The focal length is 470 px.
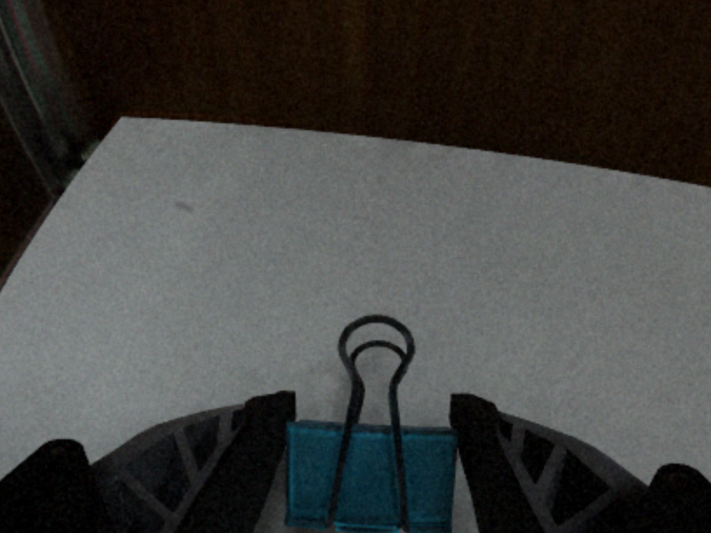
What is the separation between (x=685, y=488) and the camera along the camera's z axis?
5.0cm

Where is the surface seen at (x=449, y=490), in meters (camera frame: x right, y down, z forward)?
(0.022, 0.056, 0.106)

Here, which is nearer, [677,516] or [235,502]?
[677,516]

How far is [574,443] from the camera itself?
0.078 meters

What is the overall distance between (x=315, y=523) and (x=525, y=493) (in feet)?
0.205

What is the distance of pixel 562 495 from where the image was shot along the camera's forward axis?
7.6cm

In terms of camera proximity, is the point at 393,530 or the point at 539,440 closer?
the point at 539,440

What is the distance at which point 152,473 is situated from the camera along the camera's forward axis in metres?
0.075

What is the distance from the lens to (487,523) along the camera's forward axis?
80 millimetres

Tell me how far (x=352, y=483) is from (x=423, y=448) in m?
0.020

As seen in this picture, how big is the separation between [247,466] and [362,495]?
0.037 metres

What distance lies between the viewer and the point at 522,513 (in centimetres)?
6.3

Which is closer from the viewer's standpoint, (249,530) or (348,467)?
(249,530)

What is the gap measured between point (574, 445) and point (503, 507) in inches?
0.71

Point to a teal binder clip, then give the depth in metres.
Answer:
(355, 481), 0.108 metres

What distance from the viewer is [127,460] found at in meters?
0.070

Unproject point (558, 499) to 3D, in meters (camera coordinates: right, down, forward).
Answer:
(0.038, 0.046, 0.077)

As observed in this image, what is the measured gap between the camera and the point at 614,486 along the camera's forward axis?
63mm
